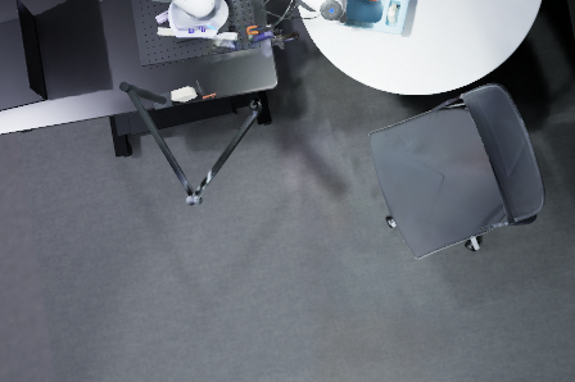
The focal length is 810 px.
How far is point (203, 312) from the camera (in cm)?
397.8
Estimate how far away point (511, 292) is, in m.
3.80
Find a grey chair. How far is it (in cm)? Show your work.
Location: (475, 183)
Opposite edges: (429, 110), (481, 234)
Size in pixels = √((481 - 429)² + (234 - 110)²) = 134 px
Actual size ≈ 51.7 cm
Distance = focal length · actual size / size in pixels = 810 · 51.7 / 134 = 312.5 cm
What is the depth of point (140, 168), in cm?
410.7
